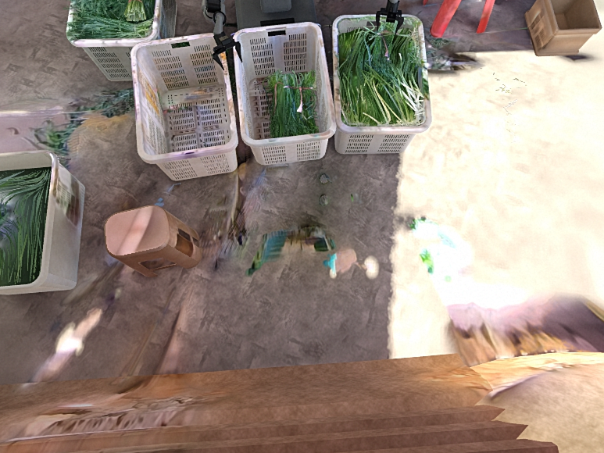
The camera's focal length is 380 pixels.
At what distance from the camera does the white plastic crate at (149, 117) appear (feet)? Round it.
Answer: 7
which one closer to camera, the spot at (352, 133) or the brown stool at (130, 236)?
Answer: brown stool at (130, 236)
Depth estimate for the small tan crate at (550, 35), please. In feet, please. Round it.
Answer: 7
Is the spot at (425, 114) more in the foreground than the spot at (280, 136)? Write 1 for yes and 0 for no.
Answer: 1
